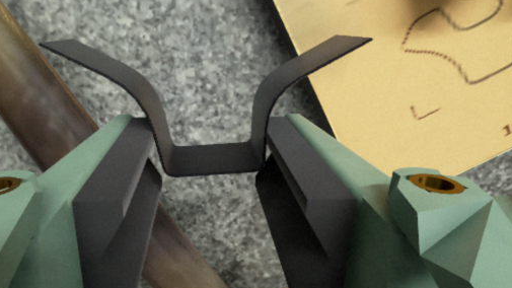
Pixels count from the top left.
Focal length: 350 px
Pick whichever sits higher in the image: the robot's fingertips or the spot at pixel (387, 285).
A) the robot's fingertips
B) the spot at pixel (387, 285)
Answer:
A)
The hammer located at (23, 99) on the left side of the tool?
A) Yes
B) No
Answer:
A)
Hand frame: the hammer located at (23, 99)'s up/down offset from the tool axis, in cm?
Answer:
up 0.5cm
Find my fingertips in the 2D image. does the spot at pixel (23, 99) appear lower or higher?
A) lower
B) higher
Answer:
B)
